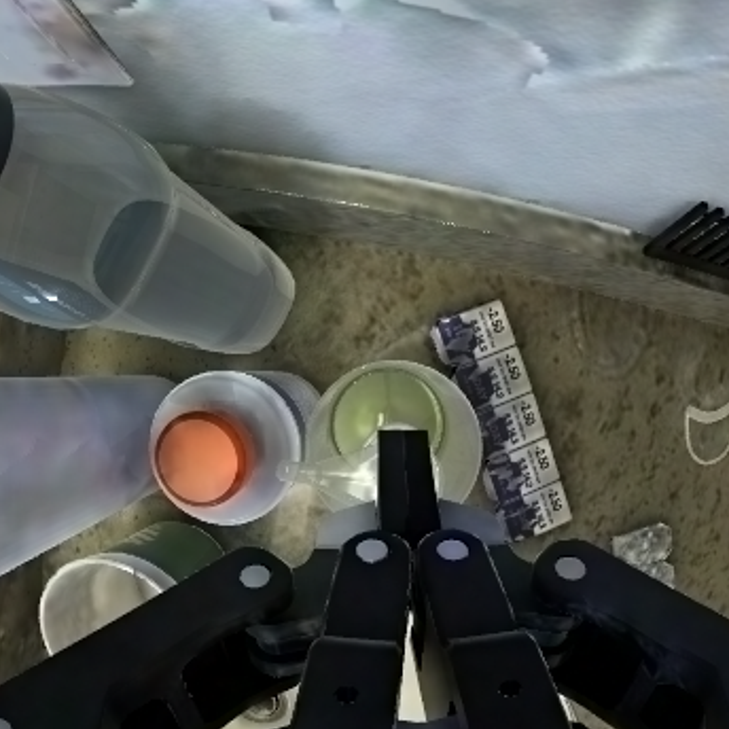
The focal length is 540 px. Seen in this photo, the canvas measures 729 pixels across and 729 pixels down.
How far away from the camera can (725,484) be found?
325 millimetres

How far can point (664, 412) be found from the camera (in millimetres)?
327

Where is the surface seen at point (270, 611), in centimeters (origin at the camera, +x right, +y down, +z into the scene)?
(-1.4, 3.7, 7.5)

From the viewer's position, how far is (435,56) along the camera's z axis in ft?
0.487

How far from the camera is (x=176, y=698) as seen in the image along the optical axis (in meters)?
0.066

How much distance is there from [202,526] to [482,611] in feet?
0.971

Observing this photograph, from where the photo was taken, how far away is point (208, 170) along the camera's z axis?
257 millimetres

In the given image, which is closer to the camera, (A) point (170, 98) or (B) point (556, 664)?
(B) point (556, 664)

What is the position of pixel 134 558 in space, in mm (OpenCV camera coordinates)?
(-113, 95, 237)

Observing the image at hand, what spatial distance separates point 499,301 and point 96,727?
0.985 feet

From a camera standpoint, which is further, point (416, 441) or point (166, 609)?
point (416, 441)

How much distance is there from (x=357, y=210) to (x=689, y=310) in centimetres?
22.2

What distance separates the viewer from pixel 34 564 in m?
0.321

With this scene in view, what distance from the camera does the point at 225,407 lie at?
0.642 ft

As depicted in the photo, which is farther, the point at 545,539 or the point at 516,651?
the point at 545,539

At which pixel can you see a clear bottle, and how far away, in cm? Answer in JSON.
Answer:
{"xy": [128, 238], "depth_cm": 14.0}

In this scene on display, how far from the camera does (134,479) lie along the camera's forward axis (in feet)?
0.756

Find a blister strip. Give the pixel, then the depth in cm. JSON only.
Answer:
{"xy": [511, 454], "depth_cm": 31.6}

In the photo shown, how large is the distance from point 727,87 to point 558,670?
15.5 centimetres
